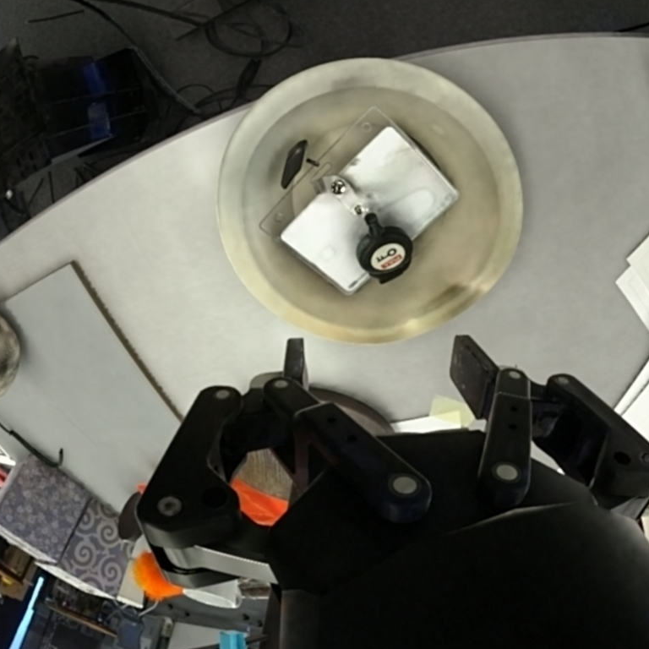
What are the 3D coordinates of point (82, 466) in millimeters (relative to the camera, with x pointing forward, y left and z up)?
(435, 327, -195)

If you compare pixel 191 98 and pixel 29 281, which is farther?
pixel 191 98

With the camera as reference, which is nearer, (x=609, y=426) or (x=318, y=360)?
(x=609, y=426)

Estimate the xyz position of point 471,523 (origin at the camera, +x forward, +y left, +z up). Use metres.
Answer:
(0.072, -0.032, -0.042)

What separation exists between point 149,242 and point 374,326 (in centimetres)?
15.9

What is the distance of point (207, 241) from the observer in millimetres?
241

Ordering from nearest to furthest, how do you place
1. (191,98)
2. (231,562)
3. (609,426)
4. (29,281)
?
(231,562)
(609,426)
(29,281)
(191,98)

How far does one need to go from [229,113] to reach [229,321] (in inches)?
5.69

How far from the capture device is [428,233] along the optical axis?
0.223 metres

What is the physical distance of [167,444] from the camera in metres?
0.367

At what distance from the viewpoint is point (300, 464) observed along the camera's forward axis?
10.8 cm

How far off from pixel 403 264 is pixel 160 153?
0.526ft

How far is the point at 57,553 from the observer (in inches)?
15.16

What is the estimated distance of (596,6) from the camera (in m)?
0.564

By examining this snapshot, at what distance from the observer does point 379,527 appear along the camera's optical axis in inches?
2.87

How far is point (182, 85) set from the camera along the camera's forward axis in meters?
0.799

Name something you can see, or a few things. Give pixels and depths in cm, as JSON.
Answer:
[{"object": "badge holder", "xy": [334, 223], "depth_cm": 20.4}]

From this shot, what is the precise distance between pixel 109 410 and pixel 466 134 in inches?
15.07
